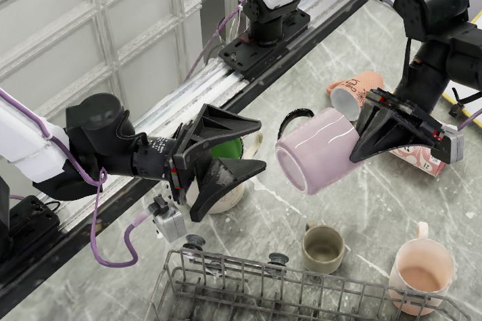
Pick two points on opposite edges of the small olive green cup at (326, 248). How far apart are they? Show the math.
Real size ≈ 6.5 cm
Edge pixels: (301, 243), (344, 252)
Size in pixels = √((344 − 301)² + (252 − 243)²) = 44 px
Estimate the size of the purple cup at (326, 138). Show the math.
Real size ≈ 11.5 cm
Edge pixels: (279, 166), (352, 124)
Size in pixels = √((352 − 279)² + (166 − 124)²) = 84 px
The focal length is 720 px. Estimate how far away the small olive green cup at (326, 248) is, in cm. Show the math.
Distance = focal length × real size ÷ size in pixels = 720 × 6.5 ÷ 44 = 106.4 cm
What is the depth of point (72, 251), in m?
1.107
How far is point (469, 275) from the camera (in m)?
1.132
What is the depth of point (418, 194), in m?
1.219
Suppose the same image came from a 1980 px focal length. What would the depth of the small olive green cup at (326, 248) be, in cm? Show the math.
Distance = focal length × real size ÷ size in pixels = 1980 × 6.5 ÷ 44 = 292.5 cm
